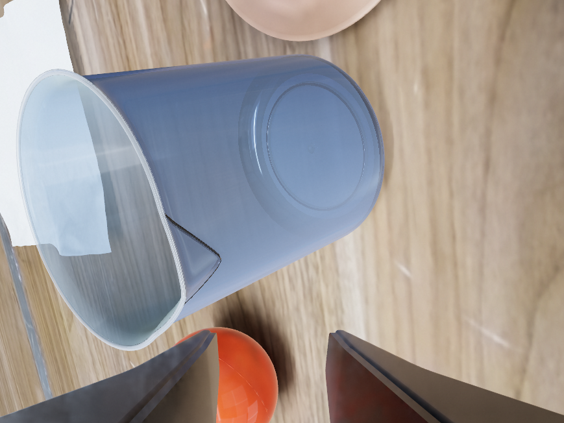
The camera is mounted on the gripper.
[request] What's the z-distance of point column 245, row 12 from the camera? No need to be exact.
[reply] Roughly 8 inches from the viewpoint.
[request] What is the distance between the camera and the translucent blue measuring cup at column 249, row 175? No need to be exact.
[reply] That's 6 inches.
[request] Distance of point column 368, row 57 from the lens? No need to be exact.
[reply] Its depth is about 8 inches.
[request] Looking at this photo, what's the depth of point column 73, row 69? No need to be exact.
[reply] Approximately 13 inches.
[request] Tell me how far into the scene point column 412, row 235 sits, measured from the camera. No need to be exact.
[reply] I'd say 8 inches.
[request] What is the distance between the camera and point column 1, row 103? No need to be exact.
[reply] Maybe 16 inches.
